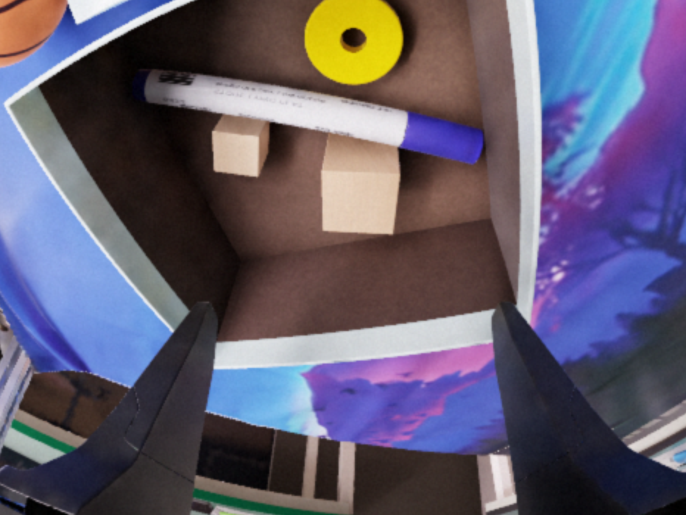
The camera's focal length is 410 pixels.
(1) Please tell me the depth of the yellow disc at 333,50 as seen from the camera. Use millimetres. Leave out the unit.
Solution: 136
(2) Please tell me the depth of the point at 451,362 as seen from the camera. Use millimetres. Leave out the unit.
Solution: 306
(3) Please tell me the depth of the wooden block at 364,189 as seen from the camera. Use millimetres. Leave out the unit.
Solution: 153
